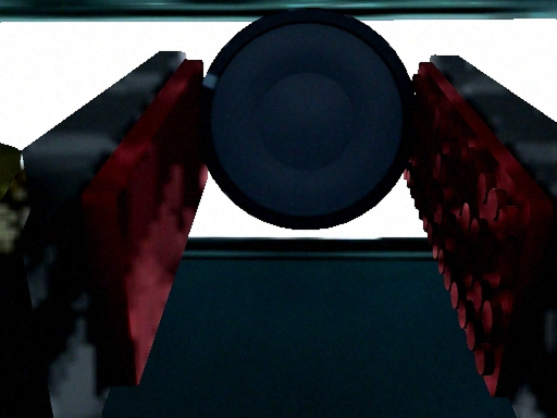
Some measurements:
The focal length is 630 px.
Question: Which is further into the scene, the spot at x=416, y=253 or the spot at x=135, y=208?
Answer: spot at x=416, y=253

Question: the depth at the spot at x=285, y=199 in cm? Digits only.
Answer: 10.6

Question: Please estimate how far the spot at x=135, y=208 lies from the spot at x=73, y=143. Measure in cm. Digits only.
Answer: 1.0

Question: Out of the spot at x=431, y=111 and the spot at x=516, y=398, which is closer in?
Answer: spot at x=516, y=398

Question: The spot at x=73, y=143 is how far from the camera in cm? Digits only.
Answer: 6.4

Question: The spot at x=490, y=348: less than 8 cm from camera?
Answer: Yes

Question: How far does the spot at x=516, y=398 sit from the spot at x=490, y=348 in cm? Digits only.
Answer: 0.5

